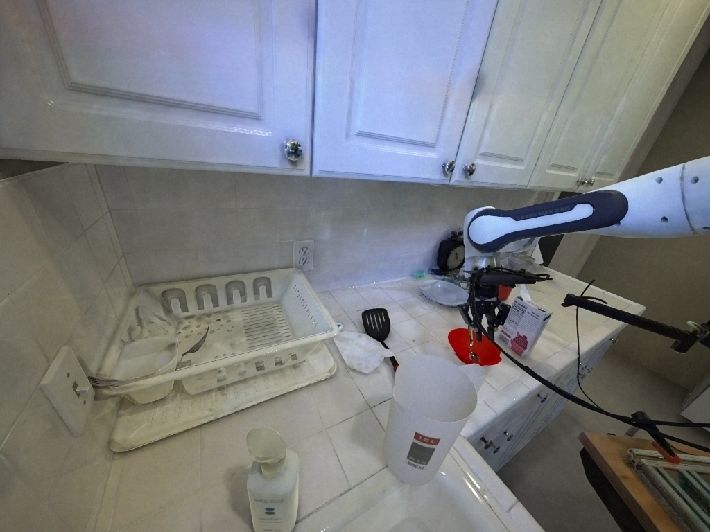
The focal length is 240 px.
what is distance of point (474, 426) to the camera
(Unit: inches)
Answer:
21.7 inches
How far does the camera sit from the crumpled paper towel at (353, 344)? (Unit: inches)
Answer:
28.4 inches
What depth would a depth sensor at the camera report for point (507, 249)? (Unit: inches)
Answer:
21.6 inches
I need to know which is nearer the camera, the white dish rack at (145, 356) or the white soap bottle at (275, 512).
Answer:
The white soap bottle
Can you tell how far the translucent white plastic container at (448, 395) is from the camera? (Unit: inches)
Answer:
18.2 inches
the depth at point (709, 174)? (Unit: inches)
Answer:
12.6 inches
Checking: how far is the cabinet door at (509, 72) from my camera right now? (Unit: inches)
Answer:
22.8 inches
